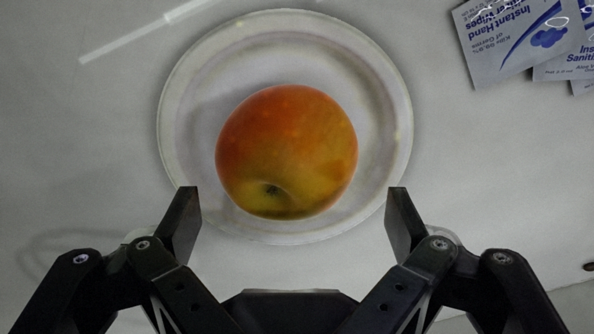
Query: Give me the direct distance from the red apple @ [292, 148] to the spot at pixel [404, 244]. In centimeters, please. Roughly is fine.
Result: 6 cm.
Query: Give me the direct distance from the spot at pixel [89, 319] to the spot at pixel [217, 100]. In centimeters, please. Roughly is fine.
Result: 13 cm.
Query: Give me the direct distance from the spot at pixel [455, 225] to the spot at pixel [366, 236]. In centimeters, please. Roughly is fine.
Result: 6 cm.
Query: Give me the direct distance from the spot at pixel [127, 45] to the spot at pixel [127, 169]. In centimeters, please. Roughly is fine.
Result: 8 cm.
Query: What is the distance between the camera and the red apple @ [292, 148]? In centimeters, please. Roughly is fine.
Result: 17 cm.
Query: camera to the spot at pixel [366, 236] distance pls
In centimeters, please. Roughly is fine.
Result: 27 cm.
